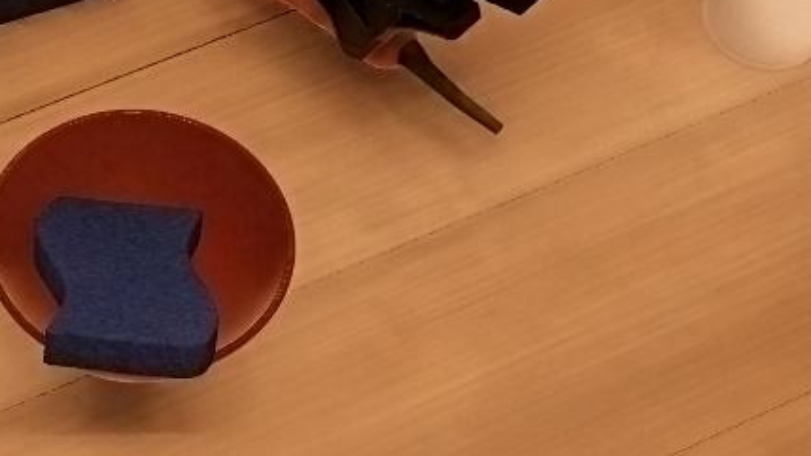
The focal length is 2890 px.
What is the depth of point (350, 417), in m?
1.340
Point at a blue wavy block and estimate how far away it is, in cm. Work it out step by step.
Location: (108, 303)
Endpoints: (41, 279), (211, 296)
Span in the image = √((211 − 41)² + (296 − 279)²) = 171 px
Real span ≈ 8.0 cm
Depth = focal length × real span ÷ span in the image = 2890 × 8.0 ÷ 171 = 135.2 cm
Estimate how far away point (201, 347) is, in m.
1.249
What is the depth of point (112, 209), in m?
1.340
